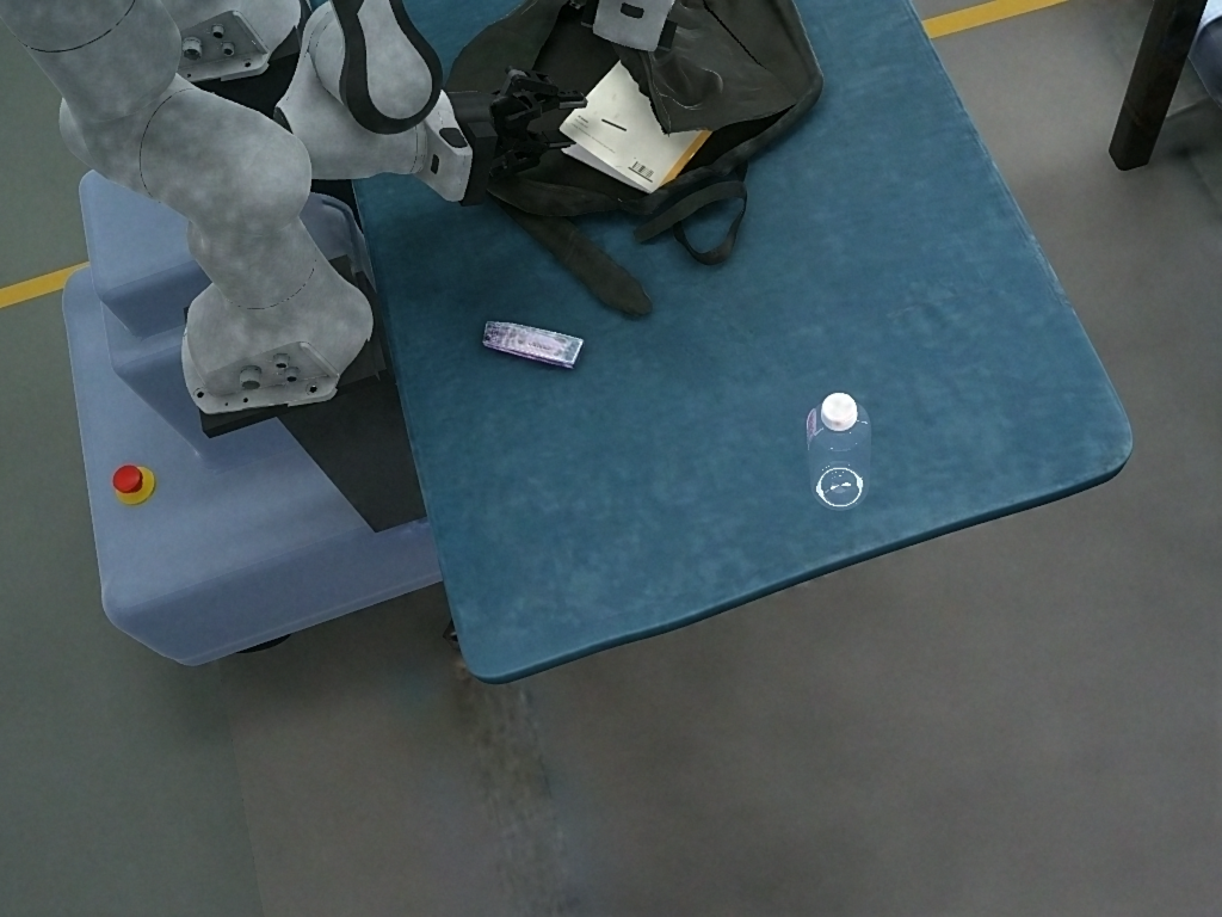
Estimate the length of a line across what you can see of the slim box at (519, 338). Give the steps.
Real span ≈ 11.5 cm
Endpoints: (484, 330), (581, 354)
Apparent span = √((581 − 484)² + (354 − 330)²) = 100 px
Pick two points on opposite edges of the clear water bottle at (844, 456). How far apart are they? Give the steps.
Real span ≈ 5.8 cm
Endpoints: (809, 456), (870, 456)
Apparent span = 870 − 809 = 61 px
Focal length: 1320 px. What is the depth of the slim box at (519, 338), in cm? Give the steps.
Distance from the camera = focal length × real span ÷ apparent span = 1320 × 11.5 ÷ 100 = 151.8 cm
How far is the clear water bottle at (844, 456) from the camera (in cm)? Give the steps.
Distance from the camera = focal length × real span ÷ apparent span = 1320 × 5.8 ÷ 61 = 125.5 cm
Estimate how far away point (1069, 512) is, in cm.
210.3
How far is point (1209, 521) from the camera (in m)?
2.06
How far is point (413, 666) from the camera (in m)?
2.16
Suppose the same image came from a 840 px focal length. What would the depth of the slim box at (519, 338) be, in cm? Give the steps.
Distance from the camera = focal length × real span ÷ apparent span = 840 × 11.5 ÷ 100 = 96.6 cm
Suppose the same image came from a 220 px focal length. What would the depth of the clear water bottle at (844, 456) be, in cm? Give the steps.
Distance from the camera = focal length × real span ÷ apparent span = 220 × 5.8 ÷ 61 = 20.9 cm
